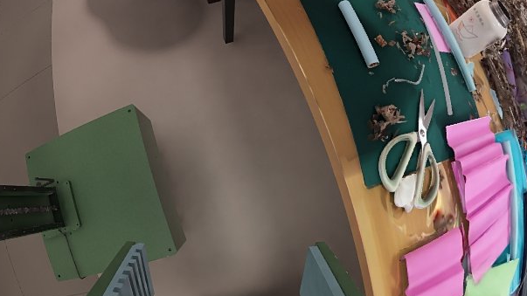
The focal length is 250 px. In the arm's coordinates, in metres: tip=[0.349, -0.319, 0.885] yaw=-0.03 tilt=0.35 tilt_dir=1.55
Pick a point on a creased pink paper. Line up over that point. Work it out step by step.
Creased pink paper: at (426, 272)
Spot straight below the gripper: (227, 197)
Gap right in the picture ≈ 0.264 m
Gap up in the picture ≈ -0.085 m
Picture right, in the arm's axes = (cos(yaw), sin(yaw)) = (cos(-0.03), sin(-0.03)) = (1.000, -0.030)
Picture up, in the arm's axes = (-sin(yaw), cos(yaw)) = (0.030, 1.000)
Move = gap right · picture right + gap up · picture up = 0.264 · (1.000, -0.030) + (-0.085) · (0.030, 1.000) = (0.261, -0.093) m
Goal = tip + move = (0.349, -0.319) + (0.261, -0.093) = (0.610, -0.412) m
Distance to move = √(0.261² + (-0.093)²) = 0.277 m
Already lined up (within 0.02 m)? 0.277 ≥ 0.02, so no
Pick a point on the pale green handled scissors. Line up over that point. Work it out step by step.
Pale green handled scissors: at (391, 185)
Spot straight below the gripper: (227, 197)
Gap right in the picture ≈ 0.197 m
Gap up in the picture ≈ 0.032 m
Picture right, in the arm's axes = (cos(yaw), sin(yaw)) = (cos(-0.03), sin(-0.03)) = (1.000, -0.030)
Picture up, in the arm's axes = (-sin(yaw), cos(yaw)) = (0.030, 1.000)
Move = gap right · picture right + gap up · picture up = 0.197 · (1.000, -0.030) + 0.032 · (0.030, 1.000) = (0.198, 0.026) m
Goal = tip + move = (0.349, -0.319) + (0.198, 0.026) = (0.547, -0.293) m
Distance to move = √(0.198² + 0.026²) = 0.200 m
Already lined up (within 0.02 m)? 0.200 ≥ 0.02, so no
